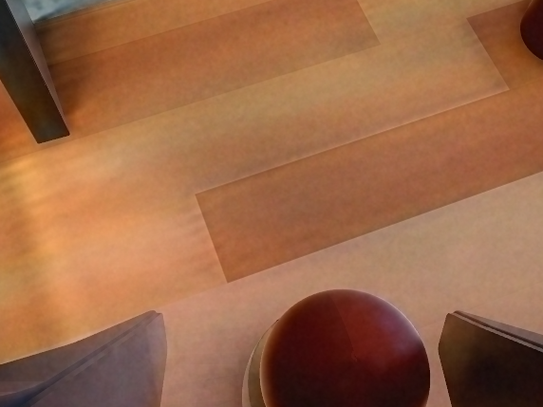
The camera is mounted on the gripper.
Which one's nearer, the dark red pawn @ (347, 349) or the spot at (46, 334)?
=> The dark red pawn @ (347, 349)
the camera and the spot at (213, 225) more than 10 cm apart? (yes/no)
=> Yes
The spot at (49, 319) or the spot at (149, 69), which one's closer?
=> The spot at (49, 319)
